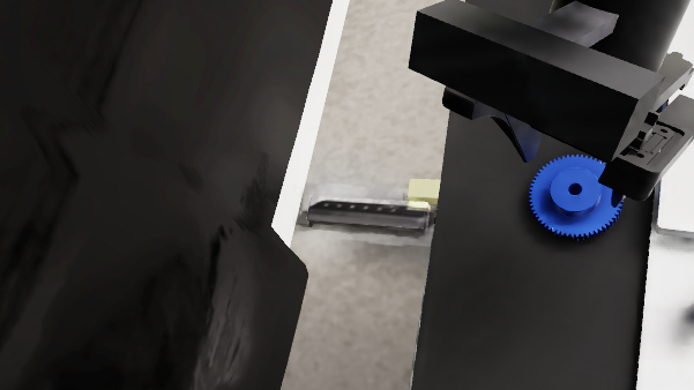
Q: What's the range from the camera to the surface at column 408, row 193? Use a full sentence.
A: The surface at column 408, row 193 has a depth from the camera of 145 cm.
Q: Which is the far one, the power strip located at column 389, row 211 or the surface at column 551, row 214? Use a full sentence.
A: Of the power strip located at column 389, row 211 and the surface at column 551, row 214, the more distant from the viewpoint is the power strip located at column 389, row 211.
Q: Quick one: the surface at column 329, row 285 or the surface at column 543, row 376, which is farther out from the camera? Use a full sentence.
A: Of the surface at column 543, row 376 and the surface at column 329, row 285, the one farther from the camera is the surface at column 329, row 285.
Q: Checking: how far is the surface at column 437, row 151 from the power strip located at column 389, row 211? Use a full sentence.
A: As the crow flies, the surface at column 437, row 151 to the power strip located at column 389, row 211 is 21 cm.
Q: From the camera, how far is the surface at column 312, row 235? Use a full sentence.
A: The surface at column 312, row 235 is at a depth of 157 cm.
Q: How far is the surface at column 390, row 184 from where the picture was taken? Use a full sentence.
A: The depth of the surface at column 390, row 184 is 154 cm.
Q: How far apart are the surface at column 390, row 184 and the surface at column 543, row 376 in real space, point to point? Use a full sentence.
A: The real-world distance between the surface at column 390, row 184 and the surface at column 543, row 376 is approximately 117 cm.
